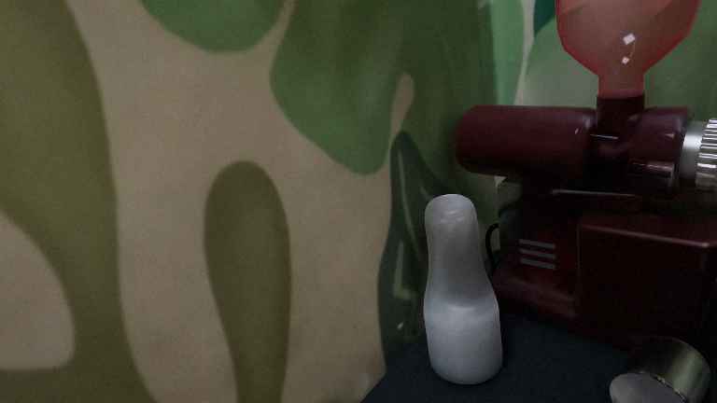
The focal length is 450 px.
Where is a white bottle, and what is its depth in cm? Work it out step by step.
Pixel: (460, 354)
Edge pixels: (423, 299), (494, 294)
Span in the image = sqrt((494 - 423)^2 + (299 - 294)^2) = 71 px
Real span: about 5.9 cm
Depth = focal length * real span / span in the image = 450 * 5.9 / 71 = 37.4 cm
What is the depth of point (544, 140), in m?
0.39
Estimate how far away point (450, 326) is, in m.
0.37
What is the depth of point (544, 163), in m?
0.40
